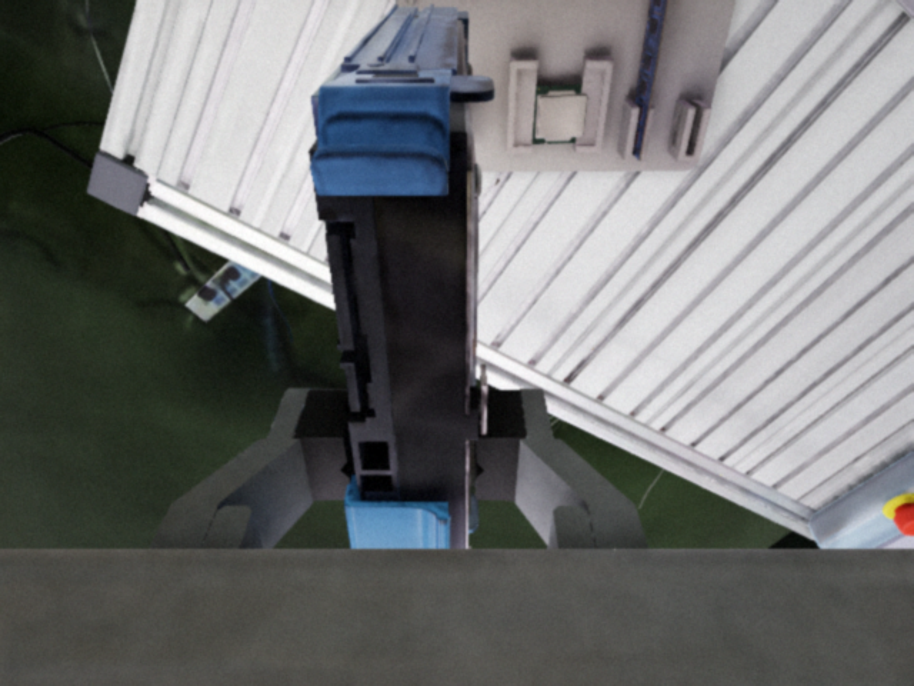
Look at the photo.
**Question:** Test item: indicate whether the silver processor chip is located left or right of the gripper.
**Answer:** right

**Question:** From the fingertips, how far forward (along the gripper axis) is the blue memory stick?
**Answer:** about 294 mm

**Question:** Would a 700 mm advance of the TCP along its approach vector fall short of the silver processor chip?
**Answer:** no

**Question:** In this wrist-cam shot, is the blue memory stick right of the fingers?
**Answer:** yes

